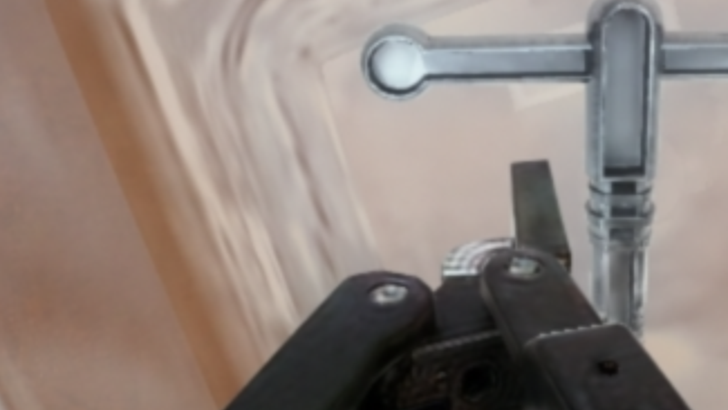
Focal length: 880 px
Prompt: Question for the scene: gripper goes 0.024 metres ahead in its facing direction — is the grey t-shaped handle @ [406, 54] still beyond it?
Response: yes

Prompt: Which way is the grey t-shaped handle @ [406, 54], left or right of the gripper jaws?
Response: left

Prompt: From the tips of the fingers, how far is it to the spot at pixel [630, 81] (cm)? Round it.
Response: 4 centimetres

